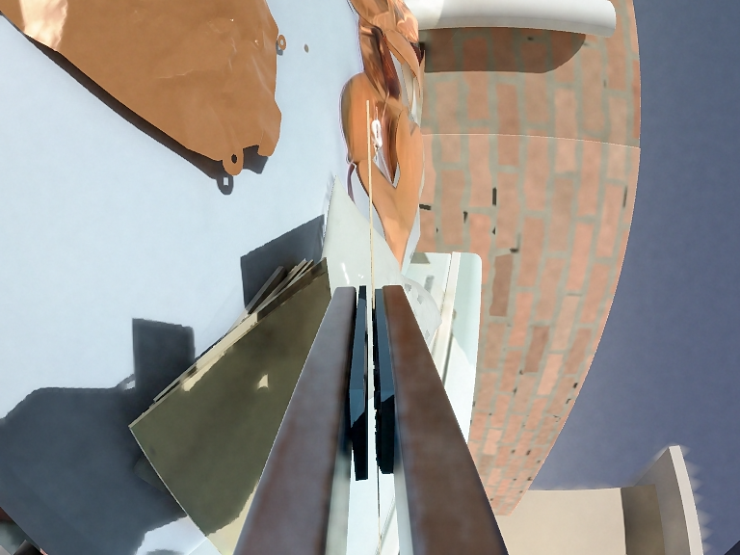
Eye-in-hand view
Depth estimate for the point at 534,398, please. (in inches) About 45.2 in.
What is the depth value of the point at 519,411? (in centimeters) Close to 120.5 cm.
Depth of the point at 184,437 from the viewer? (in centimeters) 11.6 cm.
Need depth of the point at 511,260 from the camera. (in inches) It's about 36.3 in away.
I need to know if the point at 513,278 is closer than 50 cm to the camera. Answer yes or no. no
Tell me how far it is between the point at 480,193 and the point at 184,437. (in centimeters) About 89.0 cm, straight-line.
